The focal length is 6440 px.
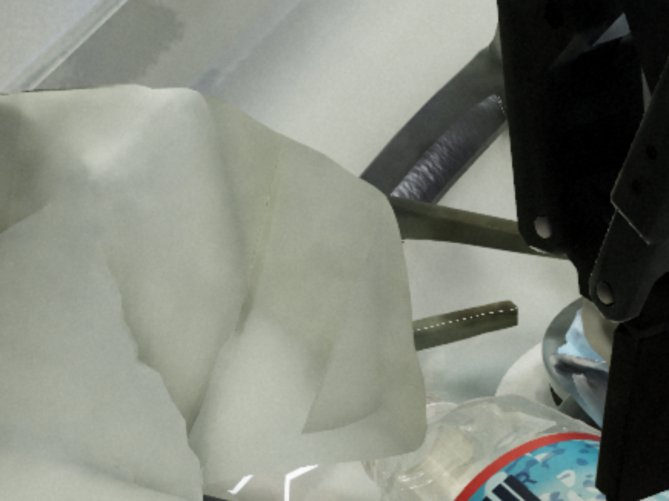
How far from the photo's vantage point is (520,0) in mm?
1204

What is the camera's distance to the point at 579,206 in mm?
1215

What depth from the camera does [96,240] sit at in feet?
4.230

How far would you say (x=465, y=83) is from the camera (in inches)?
69.25

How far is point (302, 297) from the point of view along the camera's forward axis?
51.62 inches

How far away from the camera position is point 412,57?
1.792 metres

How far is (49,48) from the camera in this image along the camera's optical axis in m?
1.539

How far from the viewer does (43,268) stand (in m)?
1.291

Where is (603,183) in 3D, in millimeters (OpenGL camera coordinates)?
(51, 13, -1220)

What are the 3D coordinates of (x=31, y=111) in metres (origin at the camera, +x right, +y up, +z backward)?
(-0.061, 0.028, -1.303)

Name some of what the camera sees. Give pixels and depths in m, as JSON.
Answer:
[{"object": "crumpled white sheet", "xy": [59, 320], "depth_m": 1.294}]
